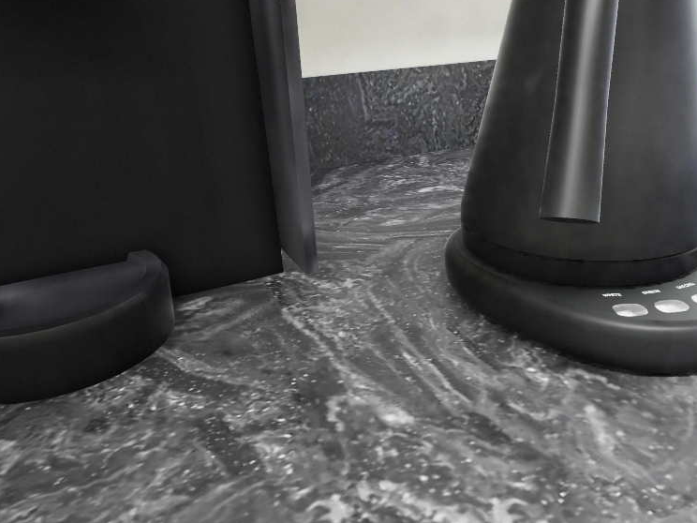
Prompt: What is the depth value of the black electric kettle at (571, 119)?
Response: The black electric kettle at (571, 119) appears at a camera distance of 218 mm.

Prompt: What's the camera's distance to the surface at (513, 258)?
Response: The surface at (513, 258) appears at a camera distance of 306 mm.

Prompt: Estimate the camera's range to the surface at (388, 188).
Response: The photo places the surface at (388, 188) at a depth of 585 mm.

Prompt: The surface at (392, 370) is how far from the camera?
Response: In this image, the depth of the surface at (392, 370) is roughly 291 mm.

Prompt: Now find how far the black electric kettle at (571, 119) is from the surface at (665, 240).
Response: The surface at (665, 240) and the black electric kettle at (571, 119) are 103 mm apart.

